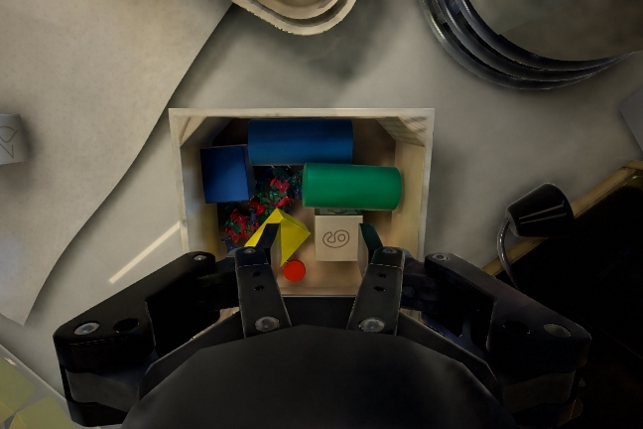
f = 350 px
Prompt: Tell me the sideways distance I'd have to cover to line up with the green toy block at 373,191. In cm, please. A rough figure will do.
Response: Right by 3 centimetres

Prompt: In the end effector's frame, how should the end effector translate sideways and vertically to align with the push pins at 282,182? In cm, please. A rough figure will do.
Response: Left by 2 centimetres; up by 2 centimetres

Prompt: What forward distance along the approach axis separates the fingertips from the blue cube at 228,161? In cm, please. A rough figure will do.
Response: 3 centimetres

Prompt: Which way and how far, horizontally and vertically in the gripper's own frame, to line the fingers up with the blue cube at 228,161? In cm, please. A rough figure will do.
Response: Left by 5 centimetres; up by 4 centimetres

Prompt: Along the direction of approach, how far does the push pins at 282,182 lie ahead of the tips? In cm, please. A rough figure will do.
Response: 5 centimetres

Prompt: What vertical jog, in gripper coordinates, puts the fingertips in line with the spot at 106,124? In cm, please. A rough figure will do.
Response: Up by 6 centimetres

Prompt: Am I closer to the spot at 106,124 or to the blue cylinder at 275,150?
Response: The blue cylinder at 275,150

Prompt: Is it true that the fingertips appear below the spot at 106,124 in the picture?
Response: Yes

